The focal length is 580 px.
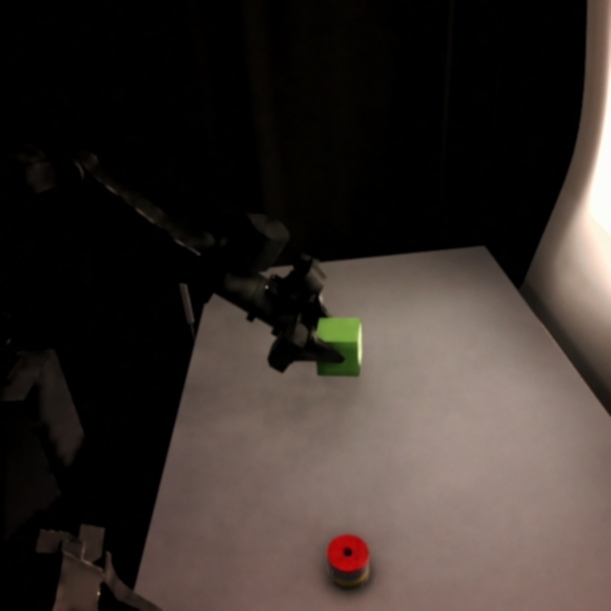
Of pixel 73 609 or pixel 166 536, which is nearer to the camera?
pixel 73 609

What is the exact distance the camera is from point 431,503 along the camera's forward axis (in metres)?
0.684

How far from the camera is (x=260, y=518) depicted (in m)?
0.682

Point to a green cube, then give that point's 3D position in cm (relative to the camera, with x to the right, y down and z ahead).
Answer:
[347, 343], at (5.8, 5.2, 80.1)

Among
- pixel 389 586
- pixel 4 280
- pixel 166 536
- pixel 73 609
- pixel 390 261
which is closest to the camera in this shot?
pixel 73 609

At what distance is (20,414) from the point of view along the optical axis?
92.5 cm

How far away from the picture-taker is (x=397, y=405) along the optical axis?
0.837 m

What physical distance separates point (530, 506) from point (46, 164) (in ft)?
2.342

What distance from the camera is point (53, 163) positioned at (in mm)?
732

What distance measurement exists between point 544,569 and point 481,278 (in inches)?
24.99

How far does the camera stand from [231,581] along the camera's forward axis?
615 millimetres

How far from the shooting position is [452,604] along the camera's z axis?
57.7 cm

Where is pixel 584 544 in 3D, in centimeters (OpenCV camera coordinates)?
(29.9, 25.6, 62.5)

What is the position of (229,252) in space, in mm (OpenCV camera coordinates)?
(-100, -70, 769)

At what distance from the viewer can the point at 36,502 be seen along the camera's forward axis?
102.7 cm

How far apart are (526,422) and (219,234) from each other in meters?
0.493

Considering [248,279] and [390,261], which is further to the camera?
[390,261]

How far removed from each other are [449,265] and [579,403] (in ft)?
1.460
